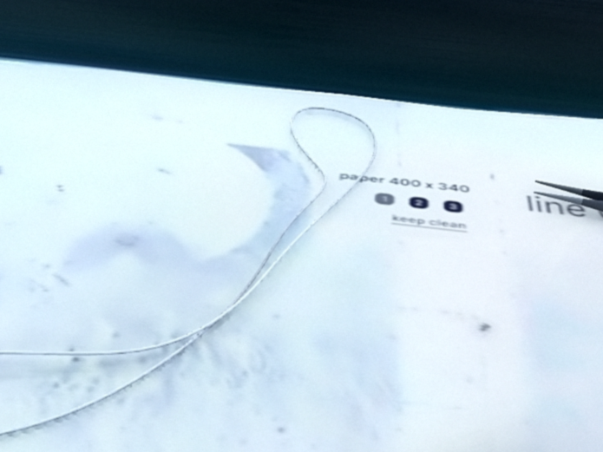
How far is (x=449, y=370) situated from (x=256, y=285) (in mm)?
77

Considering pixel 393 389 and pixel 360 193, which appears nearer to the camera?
pixel 393 389

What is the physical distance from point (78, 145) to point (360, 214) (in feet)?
0.438

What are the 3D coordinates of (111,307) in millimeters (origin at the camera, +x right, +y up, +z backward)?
(-68, -29, -329)

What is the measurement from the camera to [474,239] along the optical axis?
0.372 m

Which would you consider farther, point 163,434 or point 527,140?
point 527,140

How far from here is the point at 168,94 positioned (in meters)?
0.454

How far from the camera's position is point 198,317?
1.071 ft

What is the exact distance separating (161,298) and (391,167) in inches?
5.21

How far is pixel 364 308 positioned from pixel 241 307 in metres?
0.045

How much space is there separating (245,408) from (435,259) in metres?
0.106

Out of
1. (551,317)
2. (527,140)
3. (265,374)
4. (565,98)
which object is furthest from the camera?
(565,98)

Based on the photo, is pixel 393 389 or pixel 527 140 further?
pixel 527 140

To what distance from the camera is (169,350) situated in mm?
313

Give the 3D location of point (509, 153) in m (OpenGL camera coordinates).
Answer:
(0.100, 0.034, -0.427)

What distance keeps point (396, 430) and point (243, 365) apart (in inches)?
2.22

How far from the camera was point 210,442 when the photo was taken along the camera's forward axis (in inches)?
11.15

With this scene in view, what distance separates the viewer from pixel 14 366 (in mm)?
304

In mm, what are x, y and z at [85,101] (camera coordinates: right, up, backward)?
(-106, 62, -444)

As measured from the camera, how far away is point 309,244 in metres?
0.363

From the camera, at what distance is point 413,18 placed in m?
0.552

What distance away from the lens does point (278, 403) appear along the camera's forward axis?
11.68 inches

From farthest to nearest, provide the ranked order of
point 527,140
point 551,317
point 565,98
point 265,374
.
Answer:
point 565,98 > point 527,140 > point 551,317 > point 265,374
